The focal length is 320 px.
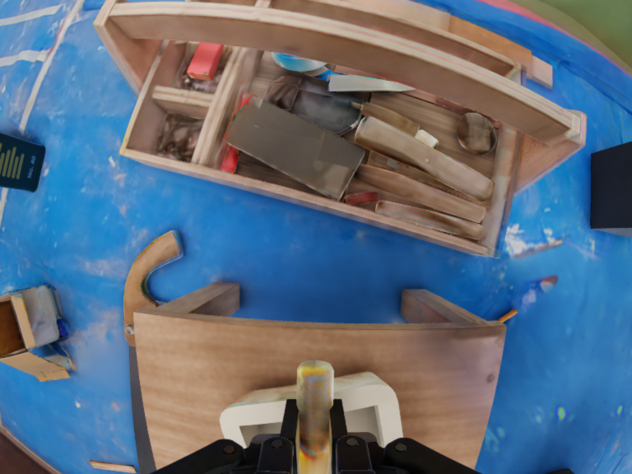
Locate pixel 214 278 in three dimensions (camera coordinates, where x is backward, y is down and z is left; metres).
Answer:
(-0.422, 0.056, 0.137)

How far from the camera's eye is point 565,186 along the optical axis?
0.41 metres

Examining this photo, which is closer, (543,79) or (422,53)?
(422,53)

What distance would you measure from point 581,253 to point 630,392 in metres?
0.40

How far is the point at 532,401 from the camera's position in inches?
16.26

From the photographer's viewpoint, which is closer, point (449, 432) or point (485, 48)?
point (449, 432)

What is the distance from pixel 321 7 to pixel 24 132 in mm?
591

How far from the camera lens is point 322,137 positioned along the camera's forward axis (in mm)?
343

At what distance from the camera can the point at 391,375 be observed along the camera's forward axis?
216 mm

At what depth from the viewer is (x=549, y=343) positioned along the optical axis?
412 millimetres

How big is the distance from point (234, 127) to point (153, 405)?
0.30m

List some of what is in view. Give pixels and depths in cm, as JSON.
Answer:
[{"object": "wooden toolbox", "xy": [463, 62], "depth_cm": 22.4}, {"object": "grey sharpening stone", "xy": [315, 152], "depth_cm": 34.3}, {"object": "brown wooden handle", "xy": [365, 176], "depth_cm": 36.4}]

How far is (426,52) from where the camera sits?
0.22m

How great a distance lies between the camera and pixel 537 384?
0.41m

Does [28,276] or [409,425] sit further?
[28,276]

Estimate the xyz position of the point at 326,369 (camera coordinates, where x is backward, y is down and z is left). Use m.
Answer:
(-0.140, 0.060, -0.005)

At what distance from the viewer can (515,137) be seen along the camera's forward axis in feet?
1.10

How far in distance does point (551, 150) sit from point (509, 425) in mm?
440
